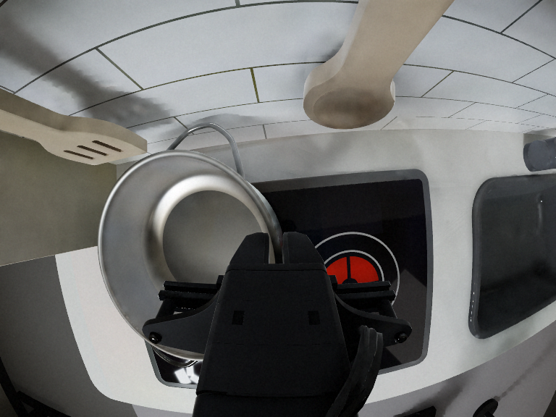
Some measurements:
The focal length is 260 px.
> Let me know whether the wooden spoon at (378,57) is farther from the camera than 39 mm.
yes
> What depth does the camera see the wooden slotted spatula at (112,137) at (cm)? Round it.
around 9 cm
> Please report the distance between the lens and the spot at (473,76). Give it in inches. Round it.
around 4 in
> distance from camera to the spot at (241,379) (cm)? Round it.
around 4 cm
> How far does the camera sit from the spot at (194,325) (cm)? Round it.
around 8 cm
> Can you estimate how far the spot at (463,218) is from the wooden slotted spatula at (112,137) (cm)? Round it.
around 27 cm
